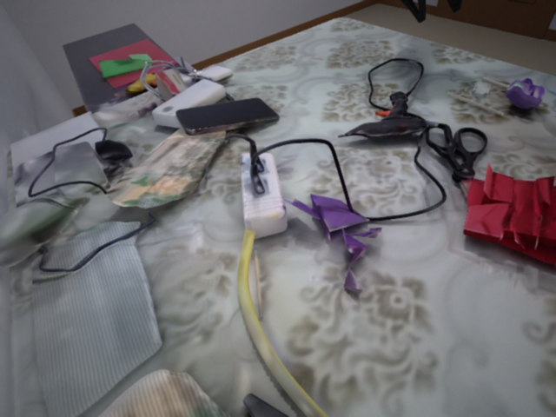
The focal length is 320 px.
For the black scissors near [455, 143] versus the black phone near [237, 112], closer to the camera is the black scissors.
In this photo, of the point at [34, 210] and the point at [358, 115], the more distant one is the point at [358, 115].
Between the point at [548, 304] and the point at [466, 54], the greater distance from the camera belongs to the point at [466, 54].
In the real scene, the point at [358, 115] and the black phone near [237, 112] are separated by 21.8 centimeters, point to point.
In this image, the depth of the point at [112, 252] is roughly 40.7 centimeters.
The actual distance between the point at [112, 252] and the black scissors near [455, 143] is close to 50.2 centimeters.
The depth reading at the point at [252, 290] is 35.5 centimeters.
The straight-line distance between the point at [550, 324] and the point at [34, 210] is 63.9 centimeters.
